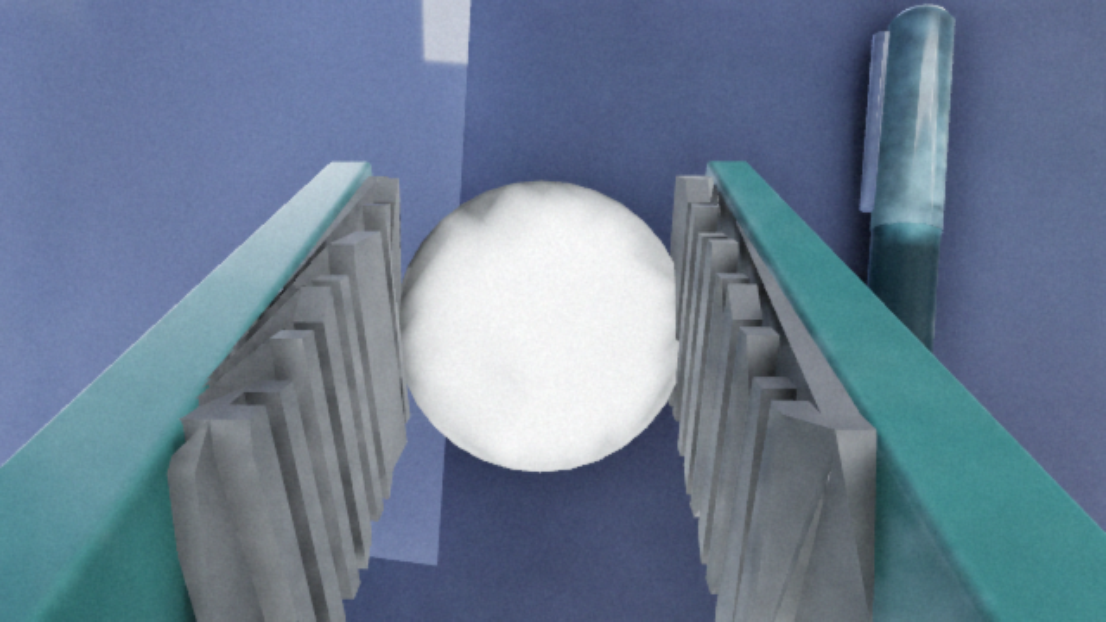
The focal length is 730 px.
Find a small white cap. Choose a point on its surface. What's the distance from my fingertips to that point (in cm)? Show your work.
Where the fingertips would meet: pixel (539, 272), depth ≈ 8.0 cm
Small white cap: pixel (588, 296), depth ≈ 7.4 cm
Ahead = object depth - fingertip depth = 7.4 - 8.0 = -0.6 cm
Right of the fingertips ≈ 0.5 cm
Down from the fingertips ≈ 0.3 cm
Total distance = √(ahead² + right² + down²) = √((-0.6)² + 0.5² + 0.3²) = 0.8 cm
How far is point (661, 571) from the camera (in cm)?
10.5
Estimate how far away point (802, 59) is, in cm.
11.5
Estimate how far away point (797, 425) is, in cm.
3.7
